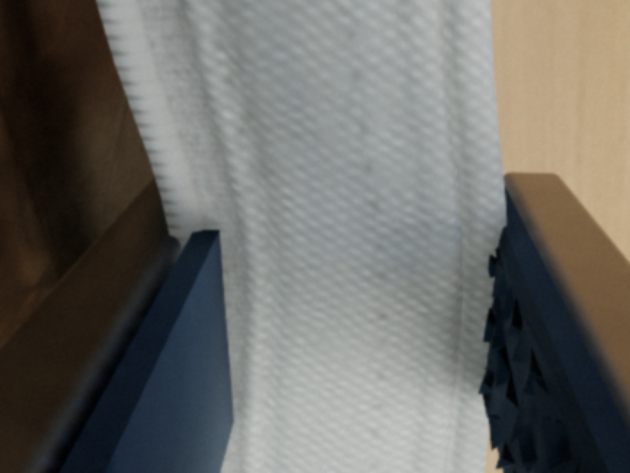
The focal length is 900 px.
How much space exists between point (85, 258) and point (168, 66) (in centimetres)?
1.5

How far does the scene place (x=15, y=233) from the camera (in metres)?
0.200

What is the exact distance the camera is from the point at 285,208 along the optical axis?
7.0 cm

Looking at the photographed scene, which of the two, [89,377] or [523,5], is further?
[523,5]

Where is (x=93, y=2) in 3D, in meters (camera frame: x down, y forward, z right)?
(-0.045, 0.176, -0.043)

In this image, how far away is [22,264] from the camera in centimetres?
20.5

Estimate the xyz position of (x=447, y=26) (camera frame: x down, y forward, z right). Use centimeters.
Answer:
(-1.5, 6.5, 1.0)

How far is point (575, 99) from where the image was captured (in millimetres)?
222

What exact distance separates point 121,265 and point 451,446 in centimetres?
4.0

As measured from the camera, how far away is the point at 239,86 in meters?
0.065

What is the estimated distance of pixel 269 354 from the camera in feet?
0.260

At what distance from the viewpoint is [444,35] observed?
6.5 centimetres

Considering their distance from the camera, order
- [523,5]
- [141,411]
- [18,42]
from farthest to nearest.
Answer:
[523,5]
[18,42]
[141,411]

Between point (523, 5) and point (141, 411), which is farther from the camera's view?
point (523, 5)

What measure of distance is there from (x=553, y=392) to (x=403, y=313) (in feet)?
0.080

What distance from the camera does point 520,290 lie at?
65 millimetres

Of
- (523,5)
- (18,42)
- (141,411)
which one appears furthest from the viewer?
(523,5)

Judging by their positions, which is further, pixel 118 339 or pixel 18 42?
pixel 18 42

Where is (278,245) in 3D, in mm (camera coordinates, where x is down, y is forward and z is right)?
(1, 72, -3)

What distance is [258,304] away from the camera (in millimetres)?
75

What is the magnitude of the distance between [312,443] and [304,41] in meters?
0.039
